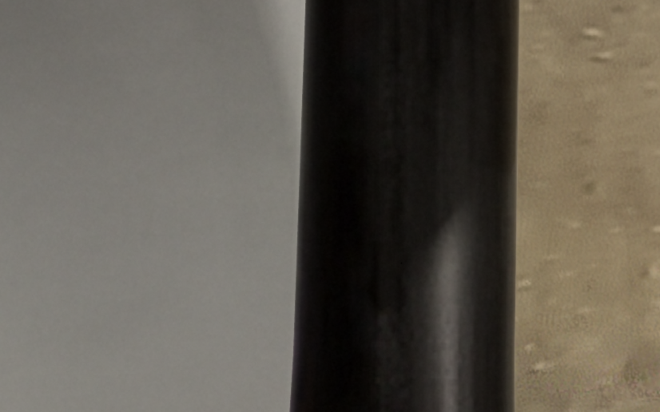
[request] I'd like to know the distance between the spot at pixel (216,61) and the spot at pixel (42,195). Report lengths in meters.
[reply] 0.086 m
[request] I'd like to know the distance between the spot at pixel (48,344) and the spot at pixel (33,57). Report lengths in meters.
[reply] 0.116 m
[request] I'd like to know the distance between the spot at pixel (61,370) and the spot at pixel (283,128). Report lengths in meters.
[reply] 0.131 m
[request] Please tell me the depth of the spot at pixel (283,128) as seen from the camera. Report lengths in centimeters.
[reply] 45.2 cm
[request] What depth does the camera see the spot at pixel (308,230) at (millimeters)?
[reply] 163 mm
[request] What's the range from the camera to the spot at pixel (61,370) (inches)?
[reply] 18.7 in
